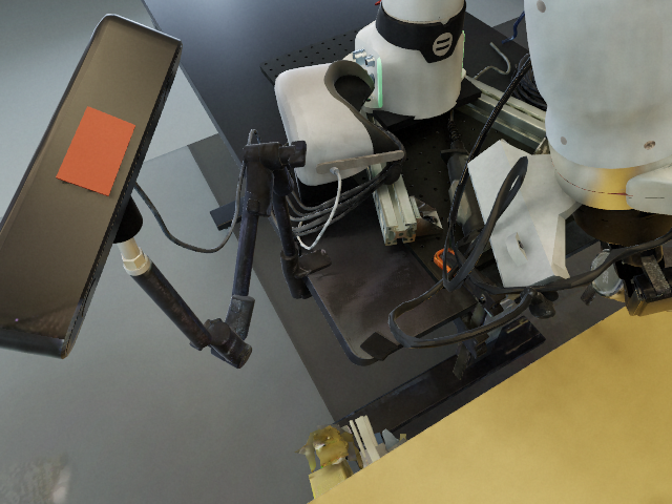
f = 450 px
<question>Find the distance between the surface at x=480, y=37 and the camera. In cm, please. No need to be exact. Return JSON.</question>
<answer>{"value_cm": 92}</answer>
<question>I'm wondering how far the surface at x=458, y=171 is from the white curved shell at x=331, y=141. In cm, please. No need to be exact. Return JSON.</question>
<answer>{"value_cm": 20}</answer>
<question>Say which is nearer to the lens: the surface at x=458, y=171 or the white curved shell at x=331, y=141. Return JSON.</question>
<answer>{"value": "white curved shell at x=331, y=141"}</answer>
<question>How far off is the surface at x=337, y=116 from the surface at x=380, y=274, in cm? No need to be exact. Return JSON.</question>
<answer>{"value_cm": 21}</answer>
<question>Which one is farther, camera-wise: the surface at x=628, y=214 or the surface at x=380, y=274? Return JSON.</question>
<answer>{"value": "surface at x=380, y=274"}</answer>
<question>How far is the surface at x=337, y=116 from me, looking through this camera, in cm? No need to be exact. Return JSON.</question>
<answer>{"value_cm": 55}</answer>
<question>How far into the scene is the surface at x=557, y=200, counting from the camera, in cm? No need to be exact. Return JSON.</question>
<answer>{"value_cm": 32}</answer>
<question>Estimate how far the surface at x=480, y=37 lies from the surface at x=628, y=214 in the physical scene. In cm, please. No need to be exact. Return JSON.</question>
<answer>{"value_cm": 75}</answer>
